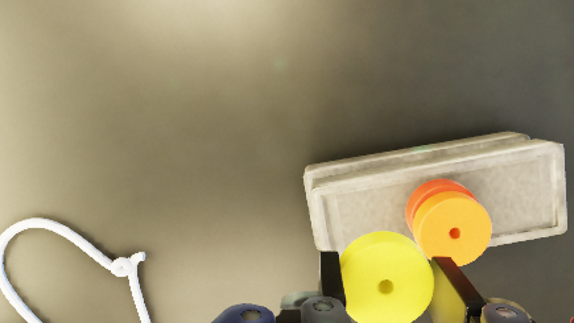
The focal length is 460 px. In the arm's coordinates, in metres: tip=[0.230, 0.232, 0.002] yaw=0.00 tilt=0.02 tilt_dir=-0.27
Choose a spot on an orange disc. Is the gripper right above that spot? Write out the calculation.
Orange disc: pixel (462, 219)
Spot straight below the gripper: (360, 217)
Offset right in the image ≈ 0.043 m
Offset up in the image ≈ 0.008 m
Image right, in the arm's axes = (cos(yaw), sin(yaw)) = (cos(0.00), sin(0.00)) = (1.000, 0.000)
Image up, in the arm's axes = (-sin(yaw), cos(yaw)) = (0.000, 1.000)
Move = offset right × image right + offset up × image up = 0.043 × (1.000, 0.000) + 0.008 × (0.000, 1.000) = (0.043, 0.008) m
New position = tip + move = (0.230, 0.232) + (0.043, 0.008) = (0.273, 0.240) m
Length of the move = √(0.043² + 0.008²) = 0.044 m
Lined up (within 0.02 m)? 0.044 ≥ 0.02, so no
